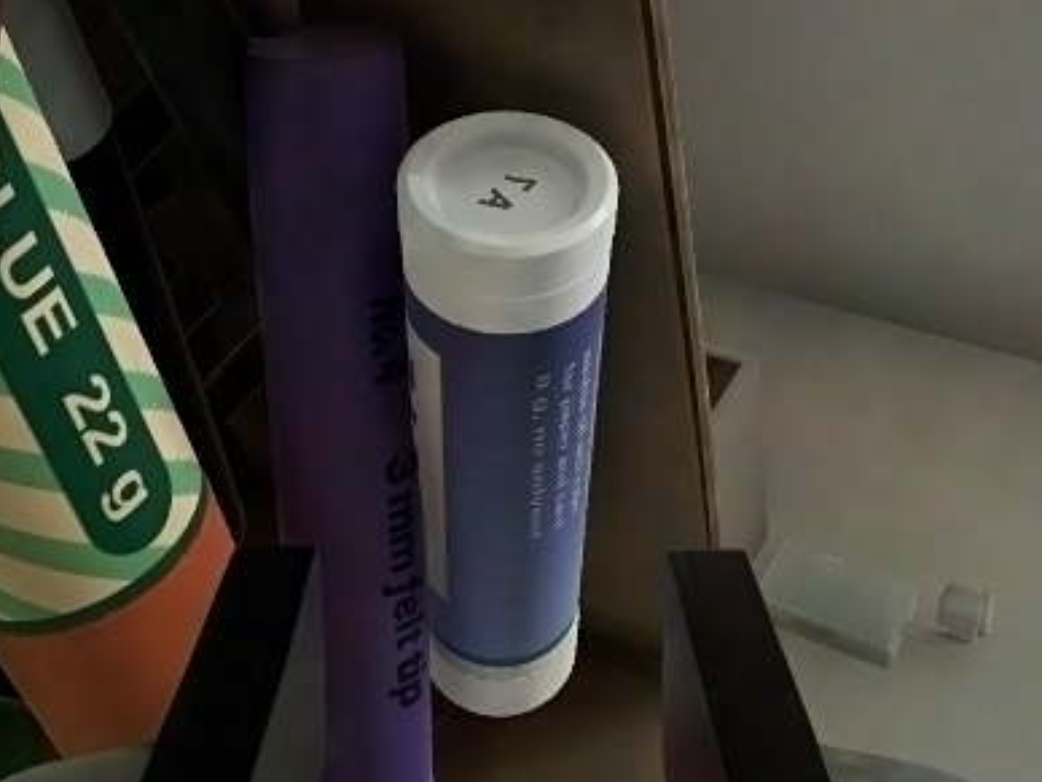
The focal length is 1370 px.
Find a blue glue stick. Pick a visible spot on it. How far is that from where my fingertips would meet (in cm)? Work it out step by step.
Where the fingertips would meet: at (492, 646), depth ≈ 12.1 cm
Blue glue stick: at (508, 573), depth ≈ 16.9 cm
Ahead = object depth - fingertip depth = 16.9 - 12.1 = 4.8 cm
Right of the fingertips ≈ 0.2 cm
Down from the fingertips ≈ 0.5 cm
Straight-line distance = √(ahead² + right² + down²) = √(4.8² + 0.2² + 0.5²) = 4.8 cm
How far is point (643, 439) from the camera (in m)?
0.18
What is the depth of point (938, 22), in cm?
159.1
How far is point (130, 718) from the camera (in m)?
0.14
